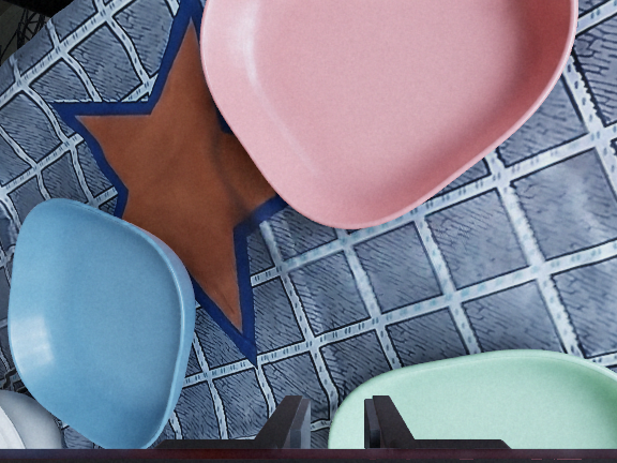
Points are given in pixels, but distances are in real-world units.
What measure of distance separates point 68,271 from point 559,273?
0.307 meters

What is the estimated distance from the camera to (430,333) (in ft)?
0.666

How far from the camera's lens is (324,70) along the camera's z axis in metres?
0.210

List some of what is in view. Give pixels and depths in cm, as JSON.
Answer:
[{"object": "blue square plate", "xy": [91, 288], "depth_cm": 30.5}]

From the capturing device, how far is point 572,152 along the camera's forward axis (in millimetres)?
166

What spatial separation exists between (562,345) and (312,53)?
0.587ft

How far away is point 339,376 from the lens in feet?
0.751

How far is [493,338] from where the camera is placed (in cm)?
19.1

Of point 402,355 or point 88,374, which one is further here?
point 88,374

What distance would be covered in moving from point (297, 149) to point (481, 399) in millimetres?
149

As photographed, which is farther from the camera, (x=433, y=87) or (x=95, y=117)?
(x=95, y=117)

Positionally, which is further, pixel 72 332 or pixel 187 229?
pixel 72 332

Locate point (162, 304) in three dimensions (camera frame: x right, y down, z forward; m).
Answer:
(-0.091, 0.046, 0.276)

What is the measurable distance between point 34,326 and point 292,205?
0.764 ft

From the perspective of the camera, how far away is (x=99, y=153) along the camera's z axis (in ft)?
0.956

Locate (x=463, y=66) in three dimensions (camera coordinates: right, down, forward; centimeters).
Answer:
(6.7, -7.1, 18.0)

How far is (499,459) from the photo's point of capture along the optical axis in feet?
0.251

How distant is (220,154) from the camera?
9.61 inches
